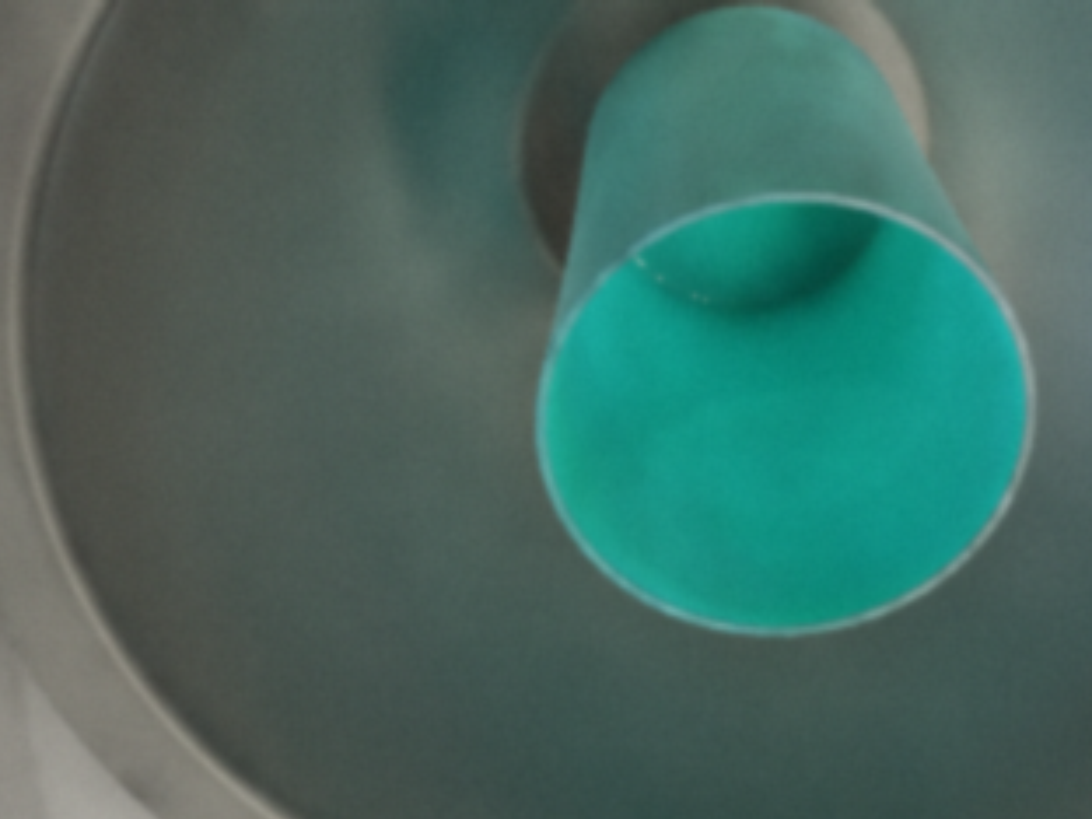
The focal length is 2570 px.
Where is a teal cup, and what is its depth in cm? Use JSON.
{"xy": [817, 330], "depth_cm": 30.7}
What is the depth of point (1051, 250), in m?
0.31
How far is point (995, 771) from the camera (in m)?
0.30
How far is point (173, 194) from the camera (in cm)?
27.7
